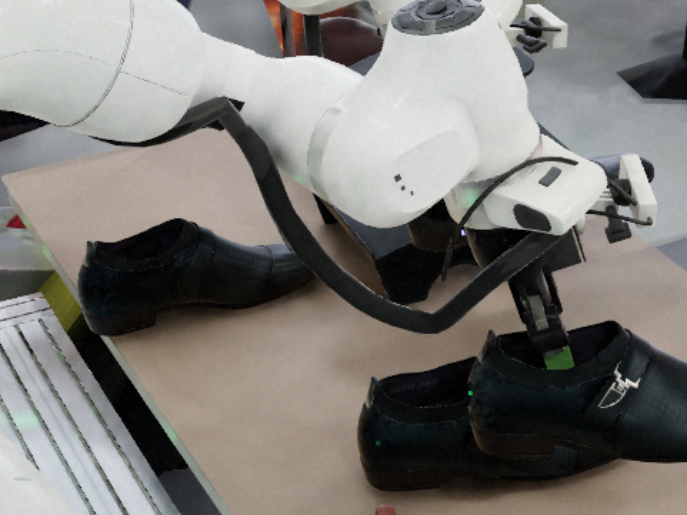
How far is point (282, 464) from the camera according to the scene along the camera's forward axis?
1765 mm

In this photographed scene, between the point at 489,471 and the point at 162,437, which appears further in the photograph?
the point at 162,437

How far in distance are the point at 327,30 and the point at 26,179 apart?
0.83 m

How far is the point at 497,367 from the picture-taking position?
1523 mm

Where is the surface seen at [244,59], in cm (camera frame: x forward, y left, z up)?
(140.2, 7.3, 14.8)

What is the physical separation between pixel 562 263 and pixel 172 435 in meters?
0.52

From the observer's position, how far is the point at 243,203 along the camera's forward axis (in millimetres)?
2253

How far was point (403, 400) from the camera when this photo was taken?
1739 mm

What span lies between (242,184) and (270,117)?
2.864 feet

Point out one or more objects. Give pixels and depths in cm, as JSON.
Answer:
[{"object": "black shoe", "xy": [106, 293], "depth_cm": 195.9}]

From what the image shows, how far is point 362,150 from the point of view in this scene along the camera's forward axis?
134.8cm

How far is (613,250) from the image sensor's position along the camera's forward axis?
209.3 cm

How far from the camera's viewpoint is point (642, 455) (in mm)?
1531

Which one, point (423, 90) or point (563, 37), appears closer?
point (423, 90)

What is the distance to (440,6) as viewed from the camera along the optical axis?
1.38m

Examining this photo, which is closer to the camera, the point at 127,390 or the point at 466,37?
the point at 466,37

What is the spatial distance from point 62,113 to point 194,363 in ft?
2.47

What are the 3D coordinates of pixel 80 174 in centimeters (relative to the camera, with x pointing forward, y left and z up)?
(235.1, 32.8, 10.3)
